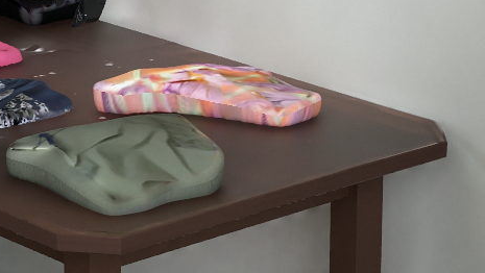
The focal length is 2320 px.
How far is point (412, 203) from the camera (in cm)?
388.6
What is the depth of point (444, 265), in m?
3.85
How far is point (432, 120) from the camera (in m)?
3.80
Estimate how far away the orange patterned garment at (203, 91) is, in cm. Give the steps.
Real span ≈ 37.2 cm
Opposite edges: (95, 83), (321, 101)
Span in pixels = sqrt((321 - 95)^2 + (101 - 83)^2) = 227 px
Distance from the camera = focal length * real span / span in pixels = 2320 * 37.2 / 227 = 380.2 cm
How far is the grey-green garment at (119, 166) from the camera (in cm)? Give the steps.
Real span ≈ 28.9 cm
Opposite edges: (31, 182), (220, 148)
Span in pixels = sqrt((220 - 31)^2 + (182 - 148)^2) = 192 px
Distance from the camera = focal length * real span / span in pixels = 2320 * 28.9 / 192 = 349.2 cm
